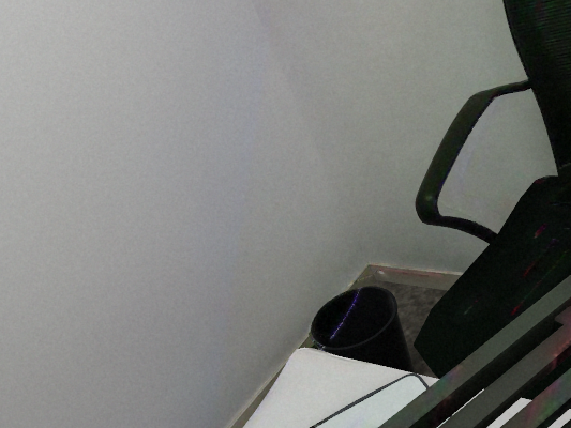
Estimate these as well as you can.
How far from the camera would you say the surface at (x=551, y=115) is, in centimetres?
114.4 centimetres or so.
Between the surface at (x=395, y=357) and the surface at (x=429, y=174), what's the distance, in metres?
Around 0.566 metres.
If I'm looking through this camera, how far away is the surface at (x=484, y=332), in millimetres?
About 1017 millimetres from the camera.
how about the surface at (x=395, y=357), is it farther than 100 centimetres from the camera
yes
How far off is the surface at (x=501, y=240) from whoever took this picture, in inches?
Estimated at 47.3 inches.
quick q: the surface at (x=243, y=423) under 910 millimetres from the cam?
no
